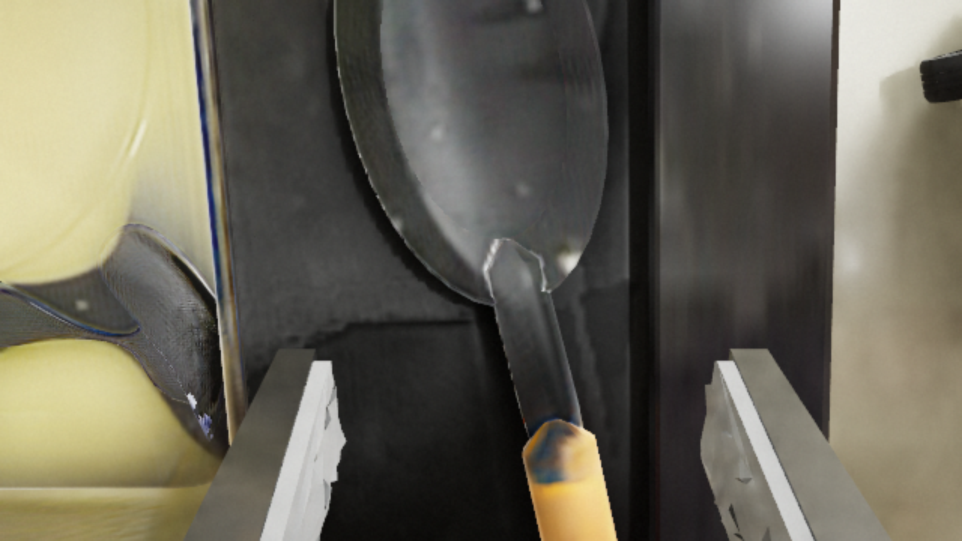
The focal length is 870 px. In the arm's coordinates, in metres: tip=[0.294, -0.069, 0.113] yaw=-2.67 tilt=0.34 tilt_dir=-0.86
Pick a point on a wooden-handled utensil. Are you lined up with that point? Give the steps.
Wooden-handled utensil: pixel (486, 105)
Going straight down, the gripper lands at: (534, 299)
Offset right in the picture ~ -0.010 m
Offset up in the picture ~ 0.038 m
Picture right, in the arm's axes = (cos(yaw), sin(yaw)) = (cos(-2.67), sin(-2.67)) = (-0.891, -0.454)
Picture up, in the arm's axes = (-sin(yaw), cos(yaw)) = (0.454, -0.891)
Move = offset right * picture right + offset up * picture up = -0.010 * (-0.891, -0.454) + 0.038 * (0.454, -0.891) = (0.026, -0.029) m
New position = tip + move = (0.294, -0.069) + (0.026, -0.029) = (0.320, -0.098) m
Length of the move = sqrt(0.026**2 + (-0.029)**2) = 0.039 m
Lined up (within 0.02 m)? 0.039 >= 0.02, so no
